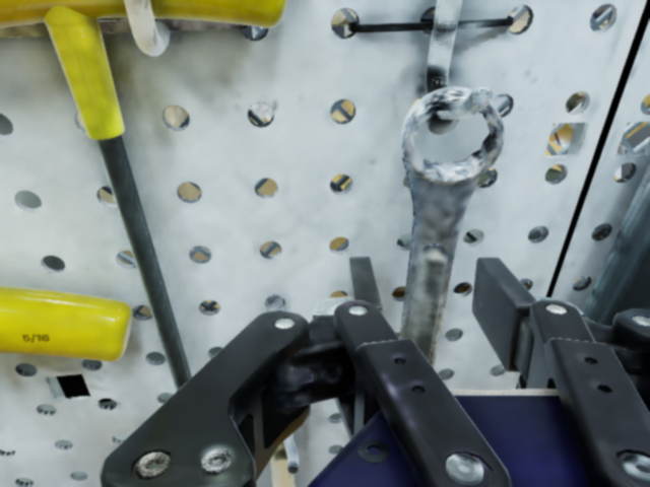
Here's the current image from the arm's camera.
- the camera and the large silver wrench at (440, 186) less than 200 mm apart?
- Yes
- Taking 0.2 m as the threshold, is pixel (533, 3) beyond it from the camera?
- No
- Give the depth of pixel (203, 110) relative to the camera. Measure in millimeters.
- 146 mm
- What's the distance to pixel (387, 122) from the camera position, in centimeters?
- 15.5 cm
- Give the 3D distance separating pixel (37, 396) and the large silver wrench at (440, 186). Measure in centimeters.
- 18.7 cm
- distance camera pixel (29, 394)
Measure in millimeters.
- 205 mm
